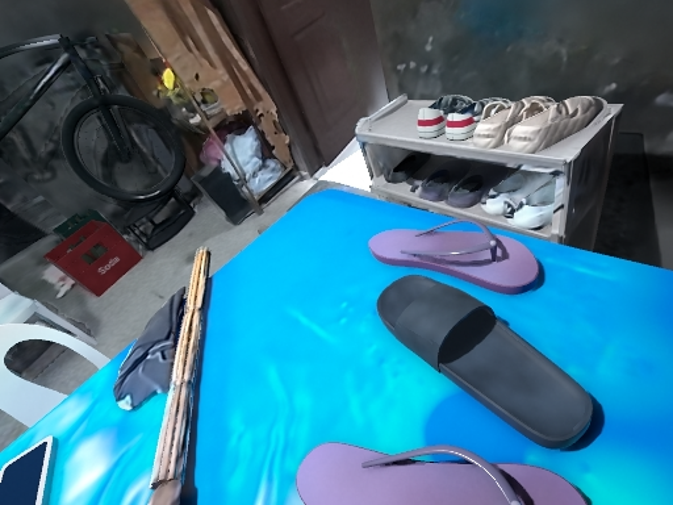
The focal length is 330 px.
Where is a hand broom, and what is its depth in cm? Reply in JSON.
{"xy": [171, 447], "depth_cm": 41.1}
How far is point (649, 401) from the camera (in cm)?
30.9
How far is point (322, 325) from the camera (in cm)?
50.6
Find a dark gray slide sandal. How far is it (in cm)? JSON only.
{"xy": [484, 367], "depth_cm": 36.4}
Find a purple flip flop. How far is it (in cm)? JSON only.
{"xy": [508, 275], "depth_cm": 43.5}
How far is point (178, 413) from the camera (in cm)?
44.9
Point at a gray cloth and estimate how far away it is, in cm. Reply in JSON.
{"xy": [155, 376], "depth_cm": 52.6}
